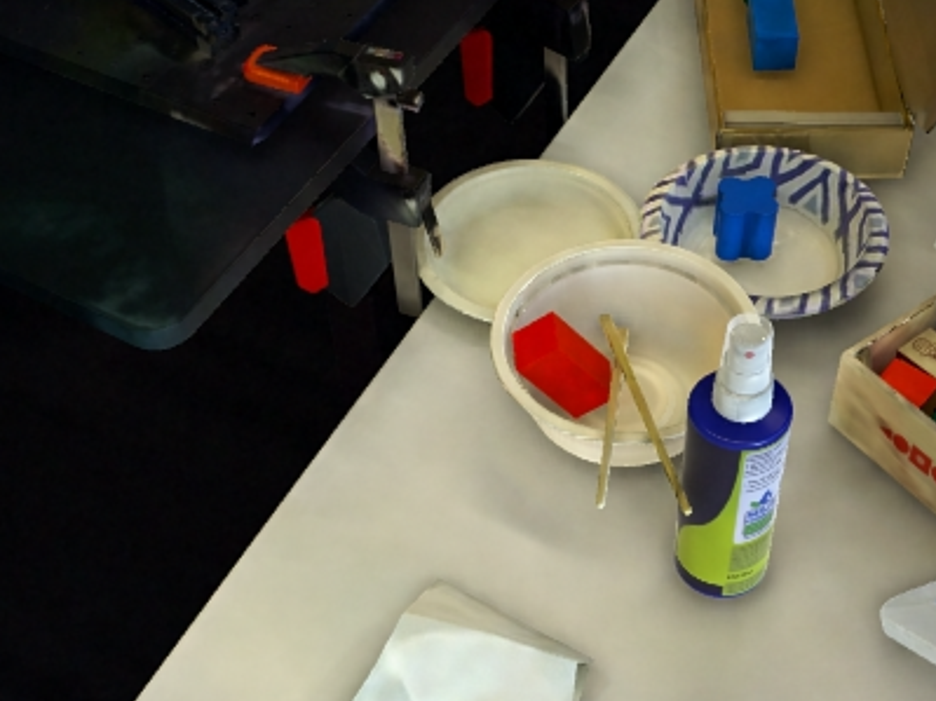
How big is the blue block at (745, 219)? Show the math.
Real size ≈ 4.8 cm
Edge pixels: (745, 181), (745, 257)
Apparent size = 257 − 181 = 76 px
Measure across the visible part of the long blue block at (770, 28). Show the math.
Real size ≈ 3.3 cm
Edge pixels: (748, 28), (797, 28)
Apparent size = 797 − 748 = 49 px
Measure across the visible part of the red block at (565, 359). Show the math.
Real size ≈ 4.0 cm
Edge pixels: (539, 391), (583, 339)
Apparent size = √((583 − 539)² + (391 − 339)²) = 68 px
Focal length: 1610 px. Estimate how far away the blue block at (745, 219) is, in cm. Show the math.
Distance = focal length × real size / apparent size = 1610 × 4.8 / 76 = 101.7 cm
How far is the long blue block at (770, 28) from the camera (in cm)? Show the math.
Distance = focal length × real size / apparent size = 1610 × 3.3 / 49 = 108.4 cm
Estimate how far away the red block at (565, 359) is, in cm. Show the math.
Distance = focal length × real size / apparent size = 1610 × 4.0 / 68 = 94.7 cm
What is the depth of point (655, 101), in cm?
113.8
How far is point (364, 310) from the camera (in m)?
1.230
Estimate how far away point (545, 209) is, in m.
1.075
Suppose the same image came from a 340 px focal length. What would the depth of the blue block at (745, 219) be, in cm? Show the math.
Distance = focal length × real size / apparent size = 340 × 4.8 / 76 = 21.5 cm
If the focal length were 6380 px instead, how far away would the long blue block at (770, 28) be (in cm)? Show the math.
Distance = focal length × real size / apparent size = 6380 × 3.3 / 49 = 429.7 cm
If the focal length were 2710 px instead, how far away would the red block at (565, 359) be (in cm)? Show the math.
Distance = focal length × real size / apparent size = 2710 × 4.0 / 68 = 159.4 cm
